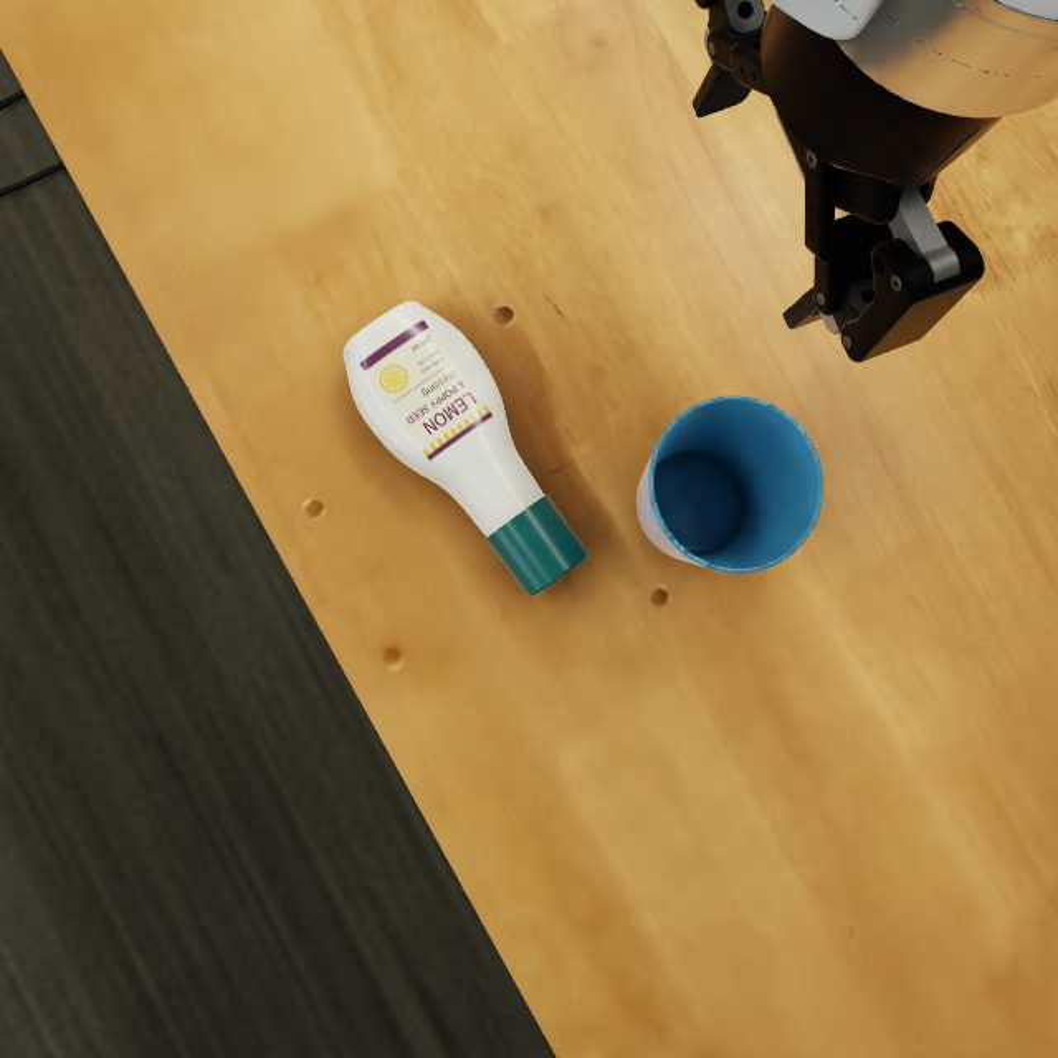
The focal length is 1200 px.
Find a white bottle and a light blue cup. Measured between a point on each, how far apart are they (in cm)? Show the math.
White bottle: pixel (435, 382), depth ≈ 55.1 cm
Light blue cup: pixel (706, 500), depth ≈ 59.3 cm
Gap across the image ≈ 14.1 cm
Depth gap = 59.3 − 55.1 = 4.2 cm
Distance = √(gap across the image² + depth gap²) = √(14.1² + 4.2²) = 14.7 cm
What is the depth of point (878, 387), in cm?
61.0
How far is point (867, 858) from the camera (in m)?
0.588
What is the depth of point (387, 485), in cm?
58.0
